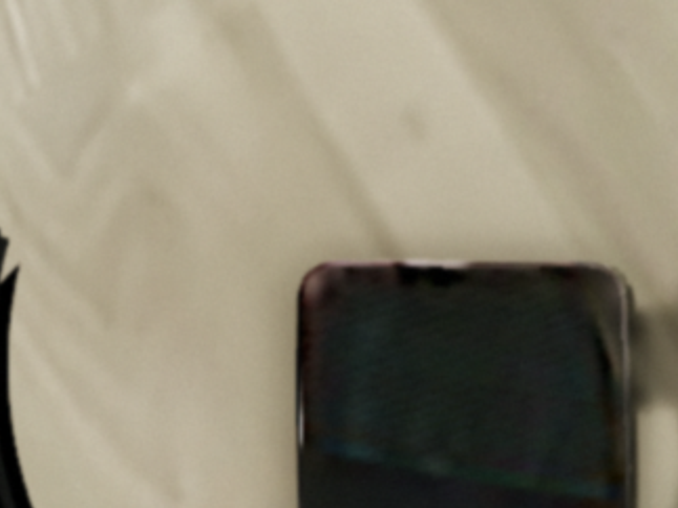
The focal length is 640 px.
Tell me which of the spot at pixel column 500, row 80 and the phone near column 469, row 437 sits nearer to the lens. The phone near column 469, row 437
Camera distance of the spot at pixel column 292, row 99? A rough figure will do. Approx. 16 cm
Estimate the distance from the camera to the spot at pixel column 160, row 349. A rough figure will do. Approx. 15 cm
